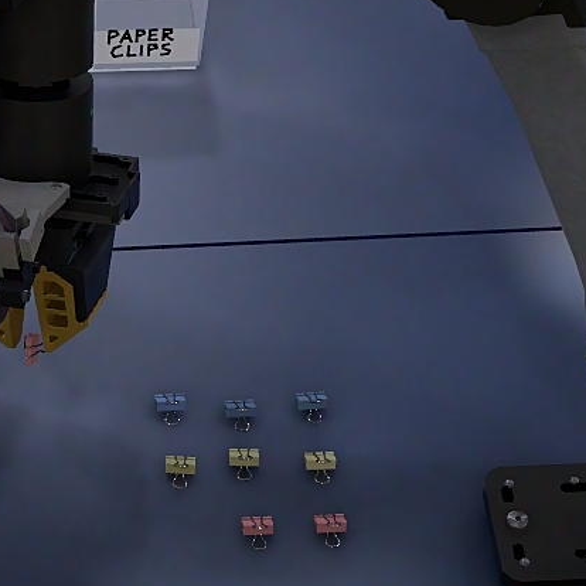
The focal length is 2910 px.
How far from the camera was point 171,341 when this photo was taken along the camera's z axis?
4.934 feet

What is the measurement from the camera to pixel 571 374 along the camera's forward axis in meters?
1.511

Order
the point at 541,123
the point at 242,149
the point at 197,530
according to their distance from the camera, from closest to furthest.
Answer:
the point at 541,123 < the point at 197,530 < the point at 242,149

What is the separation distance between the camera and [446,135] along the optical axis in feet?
5.314

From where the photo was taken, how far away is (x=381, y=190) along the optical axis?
158.8 cm

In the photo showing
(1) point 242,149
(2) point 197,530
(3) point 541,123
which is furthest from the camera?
(1) point 242,149

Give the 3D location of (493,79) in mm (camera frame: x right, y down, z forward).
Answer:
(114, -121, 1652)

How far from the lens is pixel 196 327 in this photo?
151.2cm

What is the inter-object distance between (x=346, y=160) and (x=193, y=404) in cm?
19.5

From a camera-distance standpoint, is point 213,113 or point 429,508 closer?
point 429,508

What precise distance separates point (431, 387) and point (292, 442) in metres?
0.082

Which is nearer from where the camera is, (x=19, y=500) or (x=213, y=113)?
(x=19, y=500)

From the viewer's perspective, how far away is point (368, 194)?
5.199 ft

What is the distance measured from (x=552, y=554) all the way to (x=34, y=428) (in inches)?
10.50

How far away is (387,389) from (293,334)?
0.059 meters

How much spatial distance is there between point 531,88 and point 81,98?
0.247m

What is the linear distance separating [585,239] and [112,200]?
0.782 feet

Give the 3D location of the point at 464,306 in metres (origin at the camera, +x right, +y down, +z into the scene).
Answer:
(0.091, 0.007, 1.536)

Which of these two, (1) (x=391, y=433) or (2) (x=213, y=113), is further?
(2) (x=213, y=113)

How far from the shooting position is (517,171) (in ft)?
5.266

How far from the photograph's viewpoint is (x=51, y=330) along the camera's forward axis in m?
1.435

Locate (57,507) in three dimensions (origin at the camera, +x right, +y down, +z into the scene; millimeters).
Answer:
(-115, 105, 1428)

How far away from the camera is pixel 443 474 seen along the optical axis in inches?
57.48
